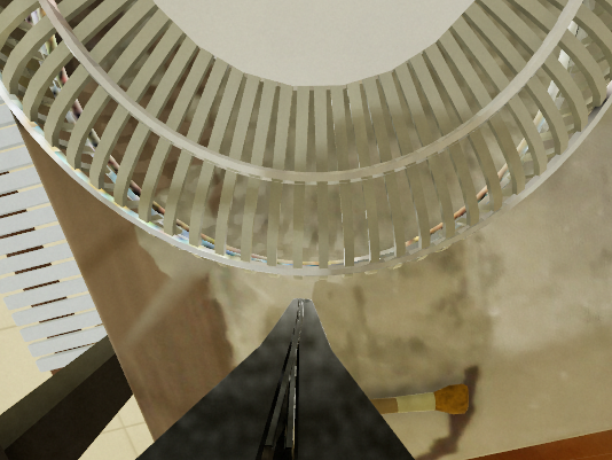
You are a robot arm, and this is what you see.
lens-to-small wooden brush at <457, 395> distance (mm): 126
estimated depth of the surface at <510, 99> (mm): 61
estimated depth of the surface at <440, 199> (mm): 68
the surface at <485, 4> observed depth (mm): 56
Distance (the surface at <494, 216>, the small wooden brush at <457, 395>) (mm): 101
